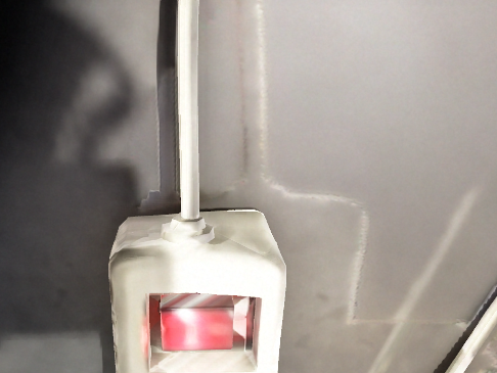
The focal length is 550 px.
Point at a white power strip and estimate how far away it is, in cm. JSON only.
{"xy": [178, 318], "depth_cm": 17.8}
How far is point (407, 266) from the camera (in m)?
0.21
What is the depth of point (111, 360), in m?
0.23
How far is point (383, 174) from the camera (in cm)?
19.8
